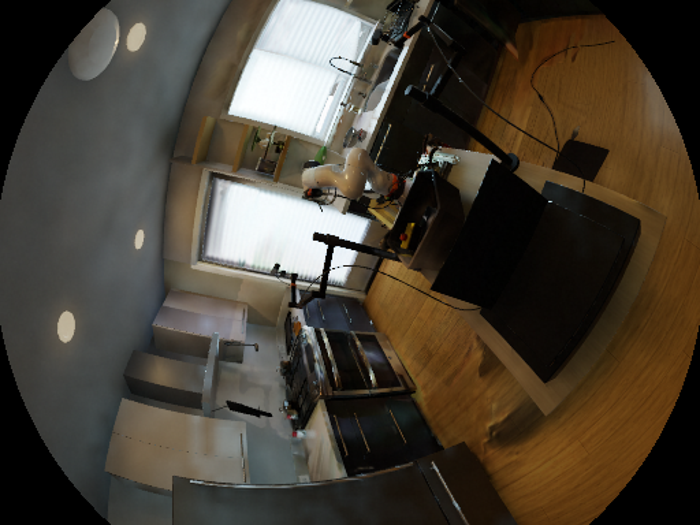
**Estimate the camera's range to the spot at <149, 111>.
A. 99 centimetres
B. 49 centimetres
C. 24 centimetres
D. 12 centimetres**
A

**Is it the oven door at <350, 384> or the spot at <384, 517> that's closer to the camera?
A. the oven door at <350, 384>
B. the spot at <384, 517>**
B

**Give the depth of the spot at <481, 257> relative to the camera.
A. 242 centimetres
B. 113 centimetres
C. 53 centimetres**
C

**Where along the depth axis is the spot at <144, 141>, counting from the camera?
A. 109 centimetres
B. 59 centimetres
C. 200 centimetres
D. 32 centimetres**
A

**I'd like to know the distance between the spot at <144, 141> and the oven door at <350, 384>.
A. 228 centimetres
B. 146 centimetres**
A

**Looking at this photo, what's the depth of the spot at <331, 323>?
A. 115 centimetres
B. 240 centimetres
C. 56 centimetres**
B

